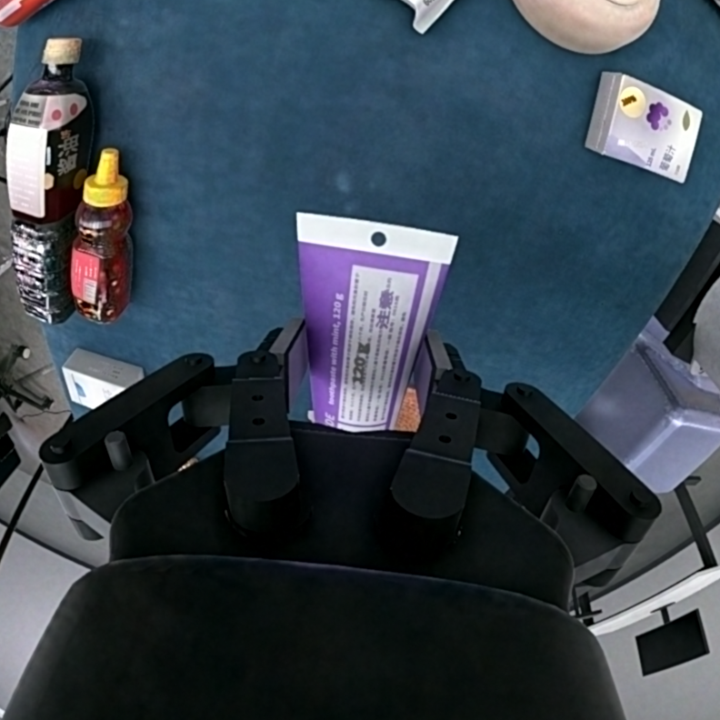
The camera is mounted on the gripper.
Measure how far the spot at pixel column 163, row 8 and the dark red squeeze bottle at column 89, row 271 are from each other. About 22.7 centimetres.
how far away is the toothpaste tube at column 354, row 351 from the camera in this shot 13.7 centimetres, roughly.
Quick one: depth of the dark red squeeze bottle at column 89, row 271? The camera is 27.7 centimetres from the dark red squeeze bottle at column 89, row 271.
